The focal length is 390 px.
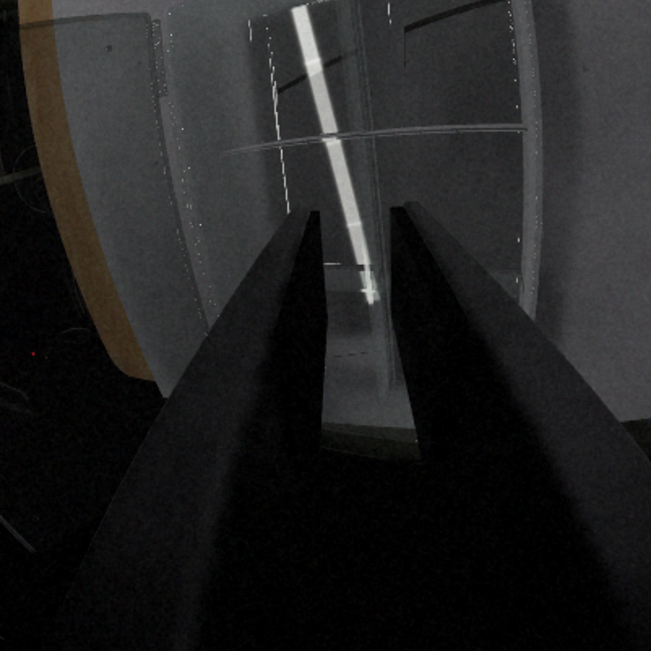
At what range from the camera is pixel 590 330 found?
14.3 centimetres

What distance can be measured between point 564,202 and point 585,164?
17mm

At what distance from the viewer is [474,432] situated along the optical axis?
39 mm

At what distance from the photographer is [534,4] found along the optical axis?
9.0 cm

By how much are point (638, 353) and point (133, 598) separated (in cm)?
19.5

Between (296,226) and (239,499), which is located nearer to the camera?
(239,499)

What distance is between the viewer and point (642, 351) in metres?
0.137

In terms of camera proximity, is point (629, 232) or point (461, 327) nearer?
point (461, 327)

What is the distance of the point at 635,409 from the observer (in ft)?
0.492

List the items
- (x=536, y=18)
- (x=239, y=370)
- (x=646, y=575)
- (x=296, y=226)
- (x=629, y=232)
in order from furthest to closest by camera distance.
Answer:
(x=629, y=232), (x=536, y=18), (x=296, y=226), (x=239, y=370), (x=646, y=575)

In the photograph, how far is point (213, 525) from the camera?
2.2 centimetres

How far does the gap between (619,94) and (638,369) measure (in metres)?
0.123

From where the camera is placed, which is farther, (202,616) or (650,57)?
(650,57)

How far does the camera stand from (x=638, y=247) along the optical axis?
4.65 inches

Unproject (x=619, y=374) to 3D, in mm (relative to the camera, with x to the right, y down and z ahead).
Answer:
(136, 28, 146)

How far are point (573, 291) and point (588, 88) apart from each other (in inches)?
3.25

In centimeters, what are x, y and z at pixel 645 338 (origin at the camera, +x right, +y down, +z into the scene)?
(14.2, 1.1, 13.3)

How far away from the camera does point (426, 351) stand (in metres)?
0.051

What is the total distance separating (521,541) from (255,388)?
0.026 meters

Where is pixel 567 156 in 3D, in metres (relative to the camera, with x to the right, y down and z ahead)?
(0.090, -0.060, 0.115)

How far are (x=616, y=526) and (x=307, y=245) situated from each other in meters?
0.058

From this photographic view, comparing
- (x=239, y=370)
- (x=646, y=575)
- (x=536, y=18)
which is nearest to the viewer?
(x=646, y=575)

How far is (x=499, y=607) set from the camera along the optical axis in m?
0.029
